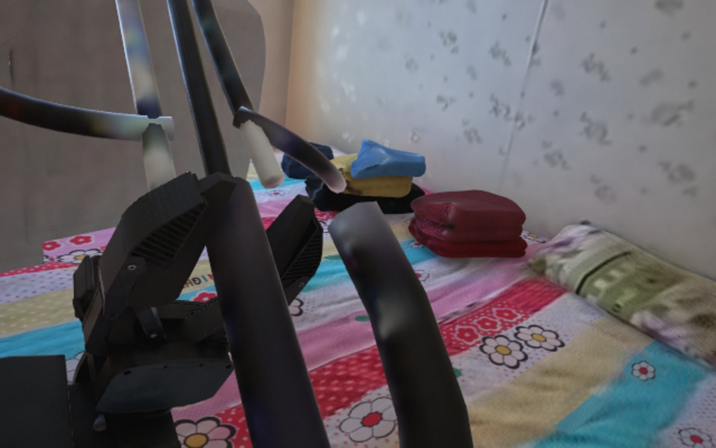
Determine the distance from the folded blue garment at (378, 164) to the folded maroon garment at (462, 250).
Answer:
around 0.33 m
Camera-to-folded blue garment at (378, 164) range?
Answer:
around 1.33 m
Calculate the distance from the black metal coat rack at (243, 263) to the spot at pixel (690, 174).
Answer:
around 1.21 m
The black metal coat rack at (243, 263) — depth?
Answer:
around 0.25 m
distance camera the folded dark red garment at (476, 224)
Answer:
around 1.20 m
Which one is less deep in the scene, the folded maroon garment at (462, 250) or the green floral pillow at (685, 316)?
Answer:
the green floral pillow
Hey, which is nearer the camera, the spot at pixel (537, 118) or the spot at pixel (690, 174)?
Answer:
the spot at pixel (690, 174)
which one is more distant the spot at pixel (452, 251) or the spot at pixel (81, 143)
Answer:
the spot at pixel (452, 251)
